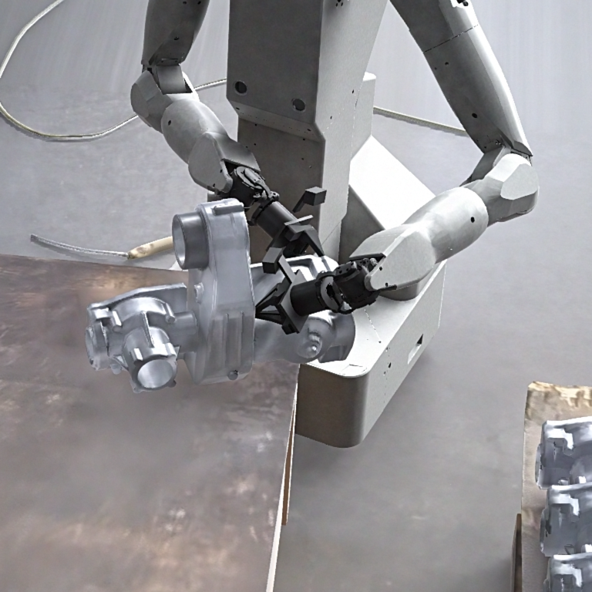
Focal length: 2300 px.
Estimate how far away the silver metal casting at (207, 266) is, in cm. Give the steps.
Physical span ≈ 31.5 cm
Endpoints: (196, 205), (228, 380)
Span in pixels = √((228 − 196)² + (380 − 205)²) = 178 px
Depth = focal length × physical span ÷ span in pixels = 2300 × 31.5 ÷ 178 = 407.0 cm
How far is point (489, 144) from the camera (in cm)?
417.8
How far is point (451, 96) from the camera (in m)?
4.160
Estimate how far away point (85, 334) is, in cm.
404.0
